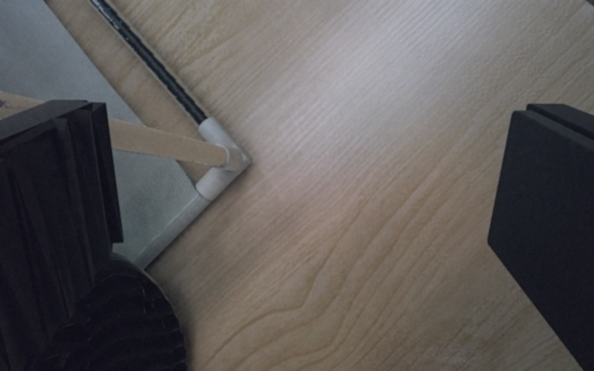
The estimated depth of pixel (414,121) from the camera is 22.1 cm.
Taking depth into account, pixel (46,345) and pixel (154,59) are 15.0 cm apart.
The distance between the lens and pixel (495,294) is 21.1 cm.
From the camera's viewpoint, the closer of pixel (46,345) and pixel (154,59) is pixel (46,345).
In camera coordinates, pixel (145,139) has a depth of 14.7 cm.
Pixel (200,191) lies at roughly 23.5 cm from the camera.
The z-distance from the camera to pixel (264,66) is 23.9 cm.
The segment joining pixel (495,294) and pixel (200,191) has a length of 15.4 cm.
